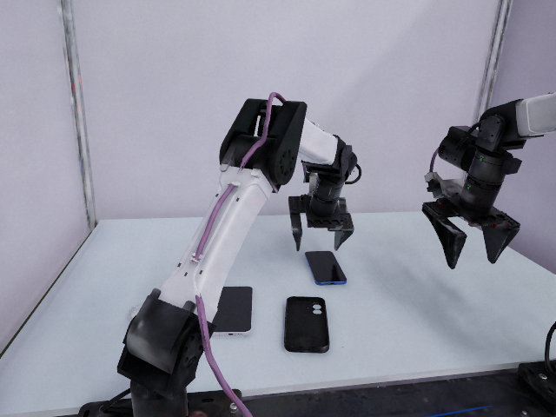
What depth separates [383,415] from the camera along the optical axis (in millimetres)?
528

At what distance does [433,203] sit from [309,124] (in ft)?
1.00

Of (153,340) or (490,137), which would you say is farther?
(490,137)

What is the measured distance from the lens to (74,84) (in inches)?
39.75

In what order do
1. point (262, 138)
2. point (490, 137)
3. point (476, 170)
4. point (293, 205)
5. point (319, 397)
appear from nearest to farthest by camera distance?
point (262, 138) → point (319, 397) → point (490, 137) → point (476, 170) → point (293, 205)

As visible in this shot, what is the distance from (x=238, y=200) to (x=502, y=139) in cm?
43.4

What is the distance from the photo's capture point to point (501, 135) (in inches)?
24.26

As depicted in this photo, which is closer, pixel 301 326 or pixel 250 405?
pixel 250 405

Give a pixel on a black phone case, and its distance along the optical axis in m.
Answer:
(304, 323), 0.709 m

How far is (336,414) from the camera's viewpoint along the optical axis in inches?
20.72

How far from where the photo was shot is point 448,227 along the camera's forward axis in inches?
27.24

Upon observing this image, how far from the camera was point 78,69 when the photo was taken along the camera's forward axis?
3.327ft

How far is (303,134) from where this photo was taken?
2.003 ft

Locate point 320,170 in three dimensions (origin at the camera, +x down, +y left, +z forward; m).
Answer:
(-0.076, -0.085, 0.792)

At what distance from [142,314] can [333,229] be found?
509mm

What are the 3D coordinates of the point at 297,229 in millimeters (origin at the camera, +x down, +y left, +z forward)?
(47, -43, 867)

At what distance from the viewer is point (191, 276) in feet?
1.51

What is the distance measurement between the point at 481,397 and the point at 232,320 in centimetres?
40.6
